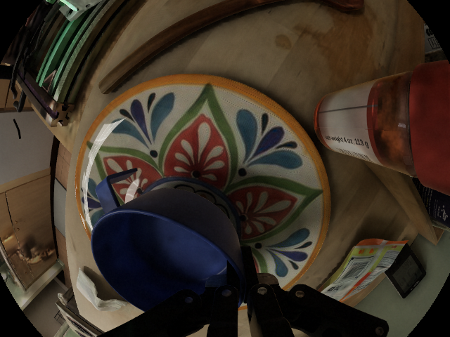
Relative to the TCP, is the snack packet at x=339, y=286 off to the right?
a: Yes
b: No
=> a
Move the end effector until it points at the wooden spoon at x=223, y=6 — how far in each direction, sideways and vertical?
a: 0.011 meters left, then 0.199 meters up
b: 0.011 meters left, then 0.199 meters down
=> a
In which direction and by how much should the end effector translate sideways to align with the white paper towel at x=88, y=289?
a: 0.270 meters right
b: 0.270 meters left
=> b
Q: Based on the wrist camera image, which vertical direction must the end effector shift to point directly at the snack packet at x=339, y=286?
a: up
b: down
=> b
